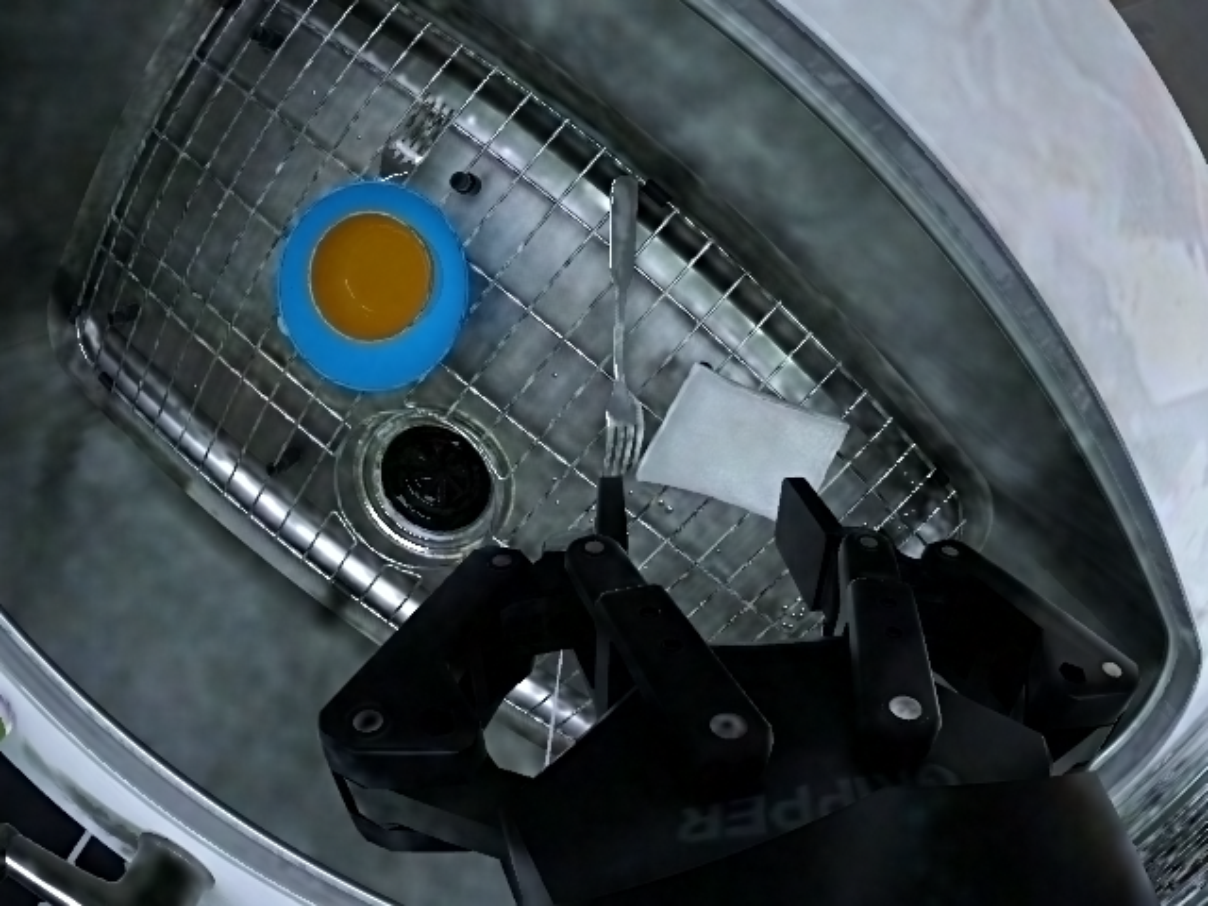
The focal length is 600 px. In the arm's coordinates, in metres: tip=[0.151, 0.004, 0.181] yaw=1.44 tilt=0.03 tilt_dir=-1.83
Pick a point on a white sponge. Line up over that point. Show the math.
White sponge: at (755, 438)
Spot straight below the gripper: (660, 366)
Error right in the picture ≈ 0.056 m
Error up in the picture ≈ -0.037 m
Picture right, in the arm's axes = (cos(yaw), sin(yaw)) = (cos(1.44), sin(1.44)) = (0.130, 0.991)
Picture up, in the arm's axes = (-sin(yaw), cos(yaw)) = (-0.991, 0.130)
Move = error right × picture right + error up × picture up = 0.056 × (0.130, 0.991) + (-0.037) × (-0.991, 0.130) = (0.044, 0.051) m
Target = tip + move = (0.151, 0.004) + (0.044, 0.051) = (0.195, 0.055) m
Length of the move = √(0.044² + 0.051²) = 0.067 m
Already lined up (within 0.02 m)? 0.067 ≥ 0.02, so no
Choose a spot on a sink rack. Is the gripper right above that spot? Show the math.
Sink rack: at (265, 40)
Spot straight below the gripper: (660, 366)
Error right in the picture ≈ -0.259 m
Error up in the picture ≈ 0.227 m
Picture right, in the arm's axes = (cos(yaw), sin(yaw)) = (cos(1.44), sin(1.44)) = (0.130, 0.991)
Picture up, in the arm's axes = (-sin(yaw), cos(yaw)) = (-0.991, 0.130)
Move = error right × picture right + error up × picture up = -0.259 × (0.130, 0.991) + 0.227 × (-0.991, 0.130) = (-0.259, -0.227) m
Target = tip + move = (0.151, 0.004) + (-0.259, -0.227) = (-0.108, -0.223) m
Length of the move = √((-0.259)² + (-0.227)²) = 0.344 m
Lined up (within 0.02 m)? 0.344 ≥ 0.02, so no
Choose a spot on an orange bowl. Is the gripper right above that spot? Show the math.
Orange bowl: at (380, 282)
Spot straight below the gripper: (660, 366)
Error right in the picture ≈ -0.167 m
Error up in the picture ≈ 0.053 m
Picture right, in the arm's axes = (cos(yaw), sin(yaw)) = (cos(1.44), sin(1.44)) = (0.130, 0.991)
Picture up, in the arm's axes = (-sin(yaw), cos(yaw)) = (-0.991, 0.130)
Move = error right × picture right + error up × picture up = -0.167 × (0.130, 0.991) + 0.053 × (-0.991, 0.130) = (-0.074, -0.159) m
Target = tip + move = (0.151, 0.004) + (-0.074, -0.159) = (0.077, -0.155) m
Length of the move = √((-0.074)² + (-0.159)²) = 0.175 m
Lined up (within 0.02 m)? 0.175 ≥ 0.02, so no
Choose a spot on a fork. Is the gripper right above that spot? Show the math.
Fork: at (621, 191)
Spot straight below the gripper: (660, 366)
Error right in the picture ≈ -0.024 m
Error up in the picture ≈ 0.101 m
Picture right, in the arm's axes = (cos(yaw), sin(yaw)) = (cos(1.44), sin(1.44)) = (0.130, 0.991)
Picture up, in the arm's axes = (-sin(yaw), cos(yaw)) = (-0.991, 0.130)
Move = error right × picture right + error up × picture up = -0.024 × (0.130, 0.991) + 0.101 × (-0.991, 0.130) = (-0.103, -0.011) m
Target = tip + move = (0.151, 0.004) + (-0.103, -0.011) = (0.048, -0.007) m
Length of the move = √((-0.103)² + (-0.011)²) = 0.104 m
Lined up (within 0.02 m)? 0.104 ≥ 0.02, so no
